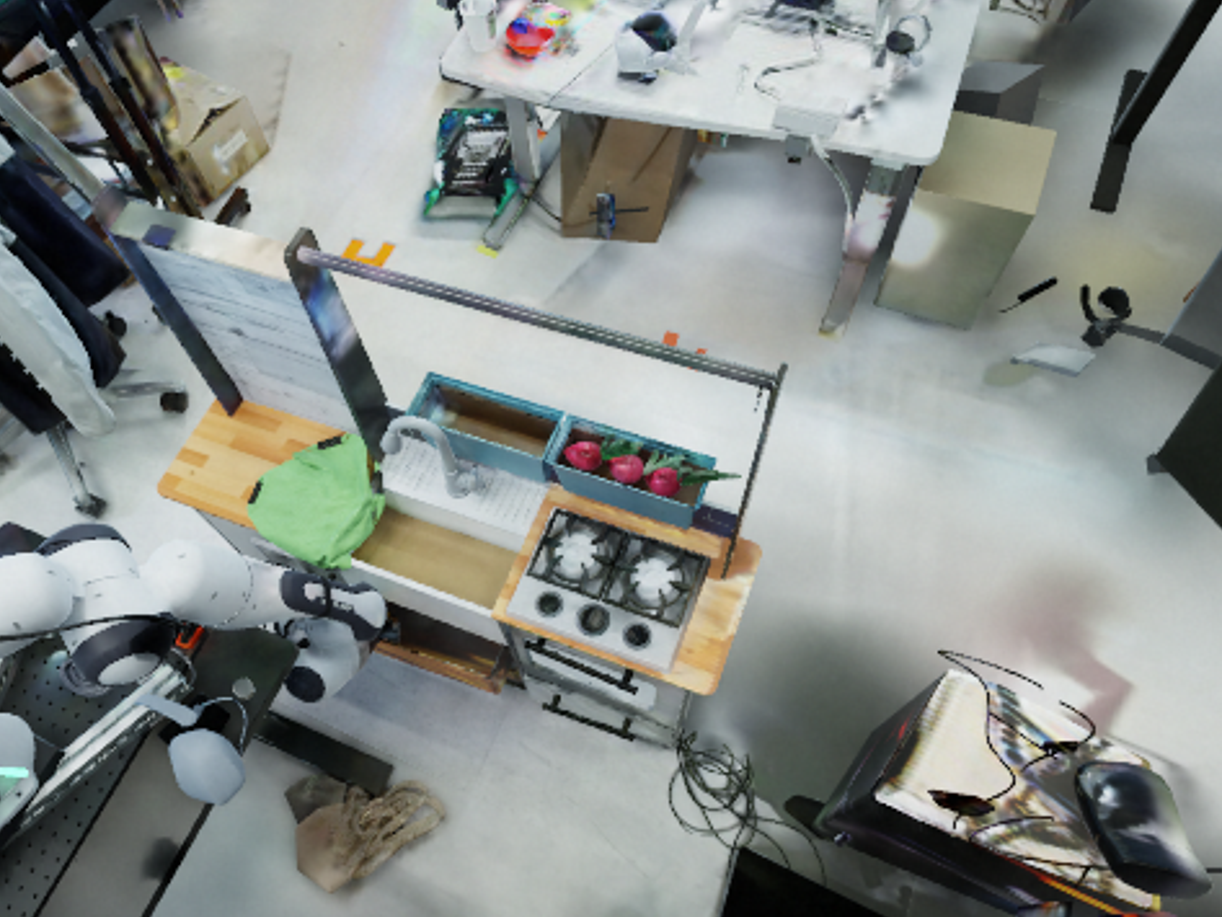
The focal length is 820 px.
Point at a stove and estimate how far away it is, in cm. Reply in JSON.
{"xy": [667, 597], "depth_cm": 139.0}
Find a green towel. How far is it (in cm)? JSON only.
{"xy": [326, 479], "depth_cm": 154.4}
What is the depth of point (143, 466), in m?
2.303
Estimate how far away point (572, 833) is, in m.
1.791
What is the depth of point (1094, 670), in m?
1.856
